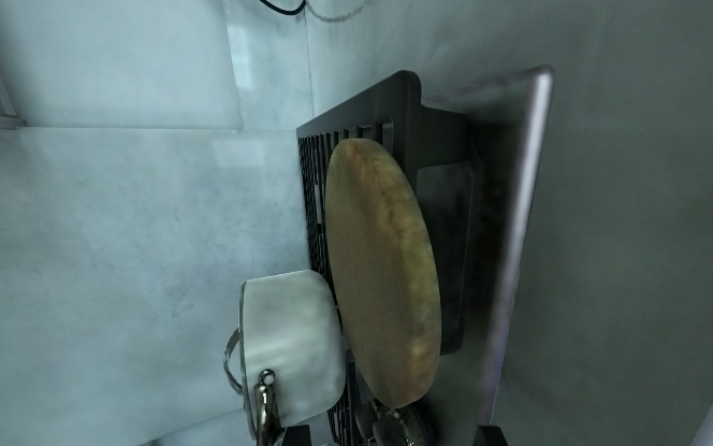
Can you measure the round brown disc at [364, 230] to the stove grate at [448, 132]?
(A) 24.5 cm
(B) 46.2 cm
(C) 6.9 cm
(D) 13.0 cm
(C) 6.9 cm
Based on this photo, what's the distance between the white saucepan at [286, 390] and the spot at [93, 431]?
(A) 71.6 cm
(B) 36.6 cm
(A) 71.6 cm
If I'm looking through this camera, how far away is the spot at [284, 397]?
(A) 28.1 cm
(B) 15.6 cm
(A) 28.1 cm
